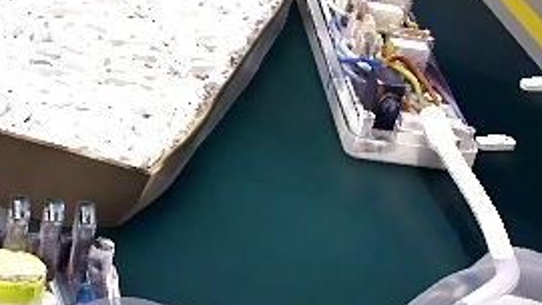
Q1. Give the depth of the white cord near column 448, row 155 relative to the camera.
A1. 60.7 cm

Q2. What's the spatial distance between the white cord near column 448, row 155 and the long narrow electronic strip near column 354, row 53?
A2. 10.4 cm

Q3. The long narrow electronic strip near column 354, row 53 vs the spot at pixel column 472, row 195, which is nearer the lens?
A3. the spot at pixel column 472, row 195

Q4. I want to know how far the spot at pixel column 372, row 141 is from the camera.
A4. 63.1 cm

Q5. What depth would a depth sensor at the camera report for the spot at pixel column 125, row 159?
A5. 53.8 cm

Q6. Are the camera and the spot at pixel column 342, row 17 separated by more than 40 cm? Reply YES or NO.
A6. YES

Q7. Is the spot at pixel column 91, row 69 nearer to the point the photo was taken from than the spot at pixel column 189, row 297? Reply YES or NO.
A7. NO

